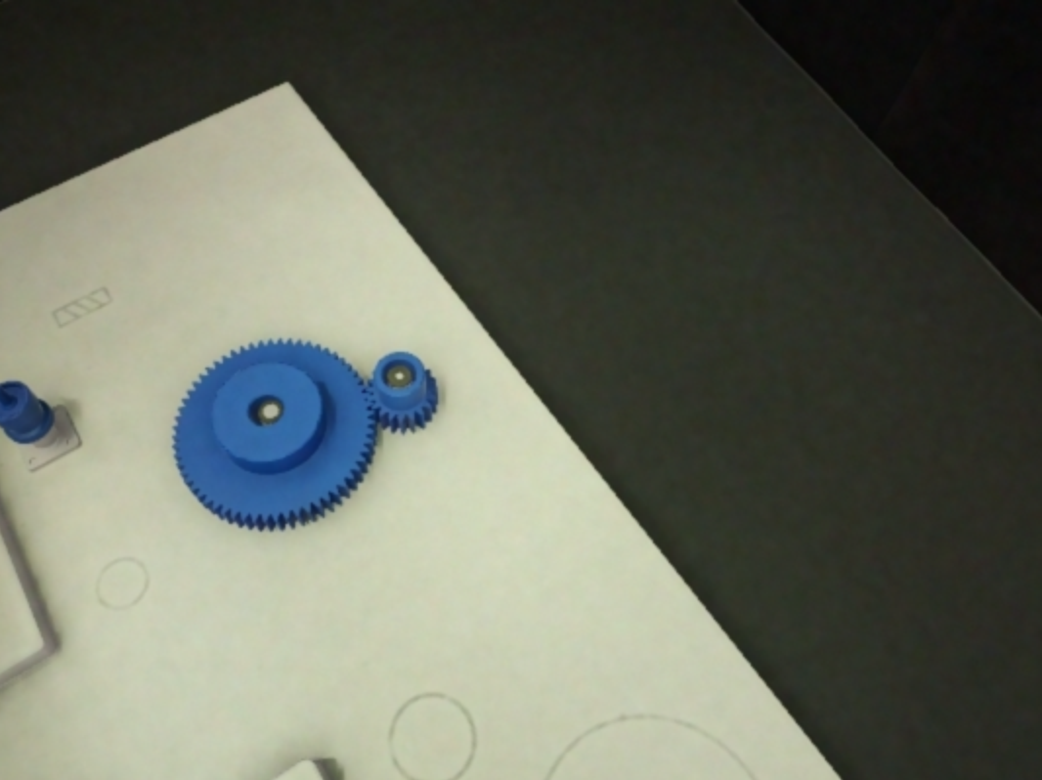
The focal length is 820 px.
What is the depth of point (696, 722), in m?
0.219
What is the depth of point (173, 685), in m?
0.227
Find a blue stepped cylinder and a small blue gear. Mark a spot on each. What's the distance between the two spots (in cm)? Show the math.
Blue stepped cylinder: at (22, 405), depth ≈ 23.9 cm
Small blue gear: at (399, 401), depth ≈ 24.7 cm
Gap in the image plane ≈ 11.0 cm
Depth gap = 24.7 - 23.9 = 0.8 cm
Distance = √(gap in the image plane² + depth gap²) = √(11.0² + 0.8²) = 11.0 cm
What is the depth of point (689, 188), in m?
0.313
